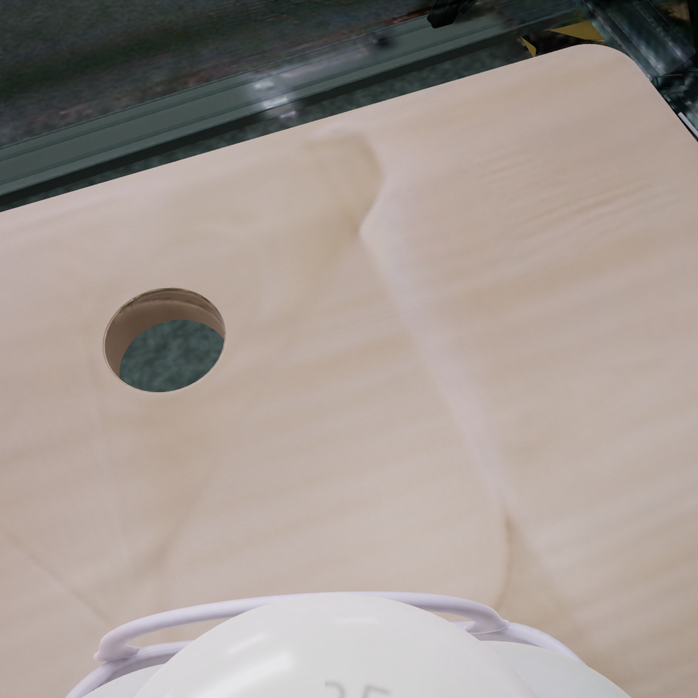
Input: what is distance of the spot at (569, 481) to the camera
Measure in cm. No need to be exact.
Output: 32 cm
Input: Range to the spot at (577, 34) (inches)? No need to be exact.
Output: 54 in
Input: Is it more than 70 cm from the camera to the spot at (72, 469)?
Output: no
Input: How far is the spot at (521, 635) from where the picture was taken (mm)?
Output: 203 mm
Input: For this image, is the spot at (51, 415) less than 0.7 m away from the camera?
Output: yes
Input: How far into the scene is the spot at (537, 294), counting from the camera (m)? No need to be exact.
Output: 0.36 m
